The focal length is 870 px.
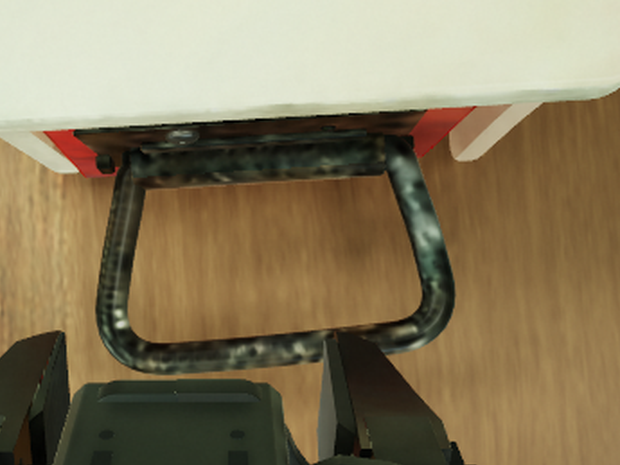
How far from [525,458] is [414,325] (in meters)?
0.07

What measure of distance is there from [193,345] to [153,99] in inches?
3.29

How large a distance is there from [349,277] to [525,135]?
74 millimetres

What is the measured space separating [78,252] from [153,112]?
0.369 ft

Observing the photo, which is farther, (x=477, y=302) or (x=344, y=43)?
(x=477, y=302)

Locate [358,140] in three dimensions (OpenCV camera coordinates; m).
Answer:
(0.013, -0.025, 0.241)

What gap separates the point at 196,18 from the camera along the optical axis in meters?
0.18

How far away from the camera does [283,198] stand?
0.938ft

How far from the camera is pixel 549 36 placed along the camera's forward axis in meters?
0.19

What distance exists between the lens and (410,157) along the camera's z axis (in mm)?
244

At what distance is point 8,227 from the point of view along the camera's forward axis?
0.915 ft

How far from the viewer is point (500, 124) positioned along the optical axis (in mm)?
242

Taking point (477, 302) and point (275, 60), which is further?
point (477, 302)

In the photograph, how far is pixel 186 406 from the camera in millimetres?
111

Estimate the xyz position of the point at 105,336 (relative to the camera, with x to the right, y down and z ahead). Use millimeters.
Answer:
(-57, 29, 238)

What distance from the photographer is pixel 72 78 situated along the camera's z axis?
180 millimetres

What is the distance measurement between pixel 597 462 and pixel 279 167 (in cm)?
14.0

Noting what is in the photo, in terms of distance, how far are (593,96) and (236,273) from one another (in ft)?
0.42

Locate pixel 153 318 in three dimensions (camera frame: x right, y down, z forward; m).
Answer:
(-0.051, 0.028, 0.278)

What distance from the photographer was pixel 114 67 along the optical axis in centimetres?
18.0
